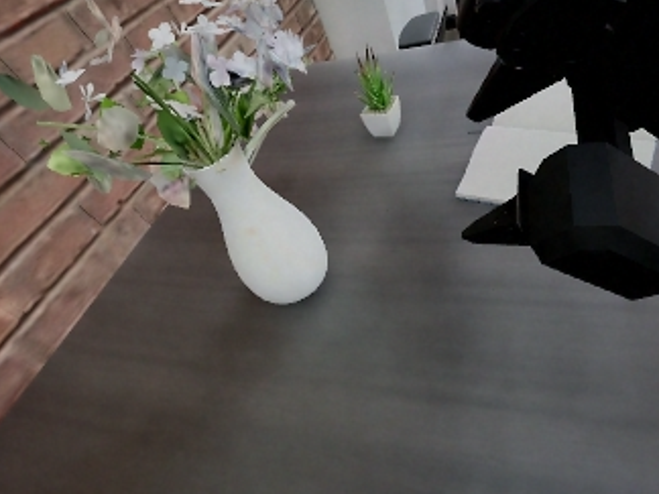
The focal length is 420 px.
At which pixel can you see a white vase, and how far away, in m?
(263, 255), 0.454 m

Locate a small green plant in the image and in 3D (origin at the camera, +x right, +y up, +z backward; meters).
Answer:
(379, 120), at (0.084, 0.203, -0.666)

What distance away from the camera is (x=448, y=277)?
0.466 meters

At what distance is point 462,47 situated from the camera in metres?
0.810

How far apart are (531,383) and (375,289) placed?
0.200 m

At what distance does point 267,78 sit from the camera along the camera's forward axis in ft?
1.077

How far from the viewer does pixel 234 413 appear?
1.504ft

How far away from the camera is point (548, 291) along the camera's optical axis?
0.408 metres

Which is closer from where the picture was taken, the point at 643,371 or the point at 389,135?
the point at 643,371

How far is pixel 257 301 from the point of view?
0.554 metres

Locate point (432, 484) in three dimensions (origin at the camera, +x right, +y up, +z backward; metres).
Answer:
(0.087, -0.197, -0.340)

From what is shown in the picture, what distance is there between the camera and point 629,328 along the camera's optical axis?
35.3cm

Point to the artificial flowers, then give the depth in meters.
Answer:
(275, 47), 0.324 meters

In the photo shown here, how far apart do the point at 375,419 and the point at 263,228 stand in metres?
0.218

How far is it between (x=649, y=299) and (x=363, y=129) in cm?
51.8

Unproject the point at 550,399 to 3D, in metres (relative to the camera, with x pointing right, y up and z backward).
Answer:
(0.193, -0.133, -0.344)

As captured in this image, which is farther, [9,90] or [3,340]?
[3,340]

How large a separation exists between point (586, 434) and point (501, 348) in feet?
0.326

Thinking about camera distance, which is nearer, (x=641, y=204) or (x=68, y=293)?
(x=641, y=204)

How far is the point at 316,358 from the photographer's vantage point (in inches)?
18.26
